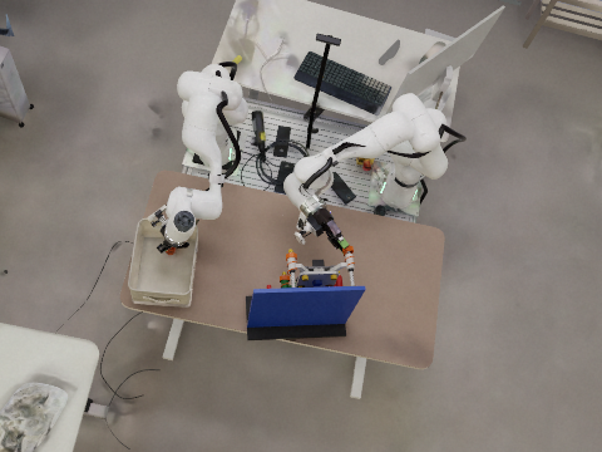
camera to the keyboard located at column 343, row 82 distance pls
(in m) 3.13
What is the depth value of the spot at column 409, row 389 (m)? 3.40
i need the depth for the white screen located at column 452, row 53
(in m) 2.84
